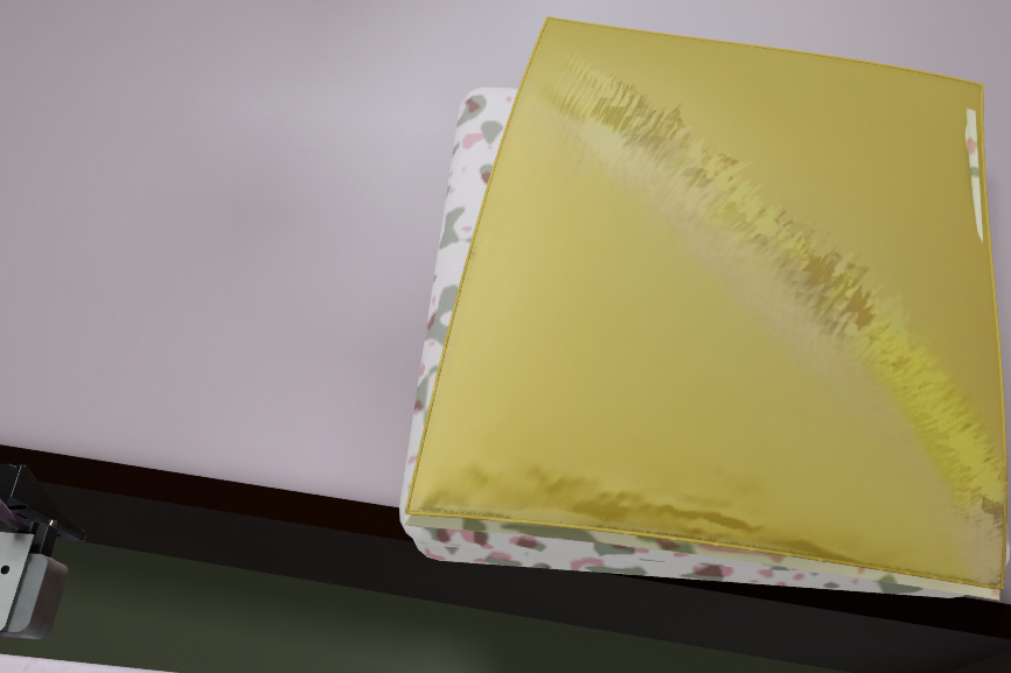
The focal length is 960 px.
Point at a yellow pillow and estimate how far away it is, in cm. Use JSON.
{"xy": [718, 360], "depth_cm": 97.1}
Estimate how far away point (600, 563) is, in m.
1.12
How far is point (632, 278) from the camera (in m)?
1.02
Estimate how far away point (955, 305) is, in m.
1.02
